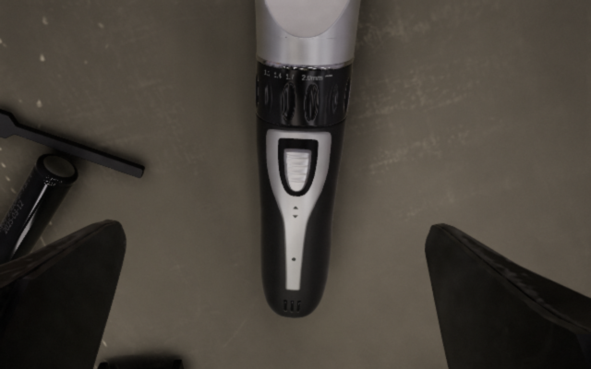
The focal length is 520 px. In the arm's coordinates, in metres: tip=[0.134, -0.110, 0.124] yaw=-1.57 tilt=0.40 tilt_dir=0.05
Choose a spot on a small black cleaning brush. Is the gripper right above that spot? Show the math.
Small black cleaning brush: at (13, 127)
Spot straight below the gripper: (284, 141)
Gap right in the picture ~ -0.121 m
Gap up in the picture ~ -0.013 m (measured in the arm's xy plane; from this camera angle, the point appears above the landing spot)
Picture right, in the arm's axes = (cos(yaw), sin(yaw)) = (cos(-1.57), sin(-1.57)) = (0.001, -1.000)
Picture up, in the arm's axes = (-sin(yaw), cos(yaw)) = (1.000, 0.001)
Move = gap right * picture right + gap up * picture up = -0.121 * (0.001, -1.000) + (-0.013) * (1.000, 0.001) = (-0.013, 0.121) m
Target = tip + move = (0.134, -0.110) + (-0.013, 0.121) = (0.121, 0.011) m
Distance to move = sqrt((-0.013)**2 + 0.121**2) = 0.122 m
Lined up (within 0.02 m)? 0.122 >= 0.02, so no
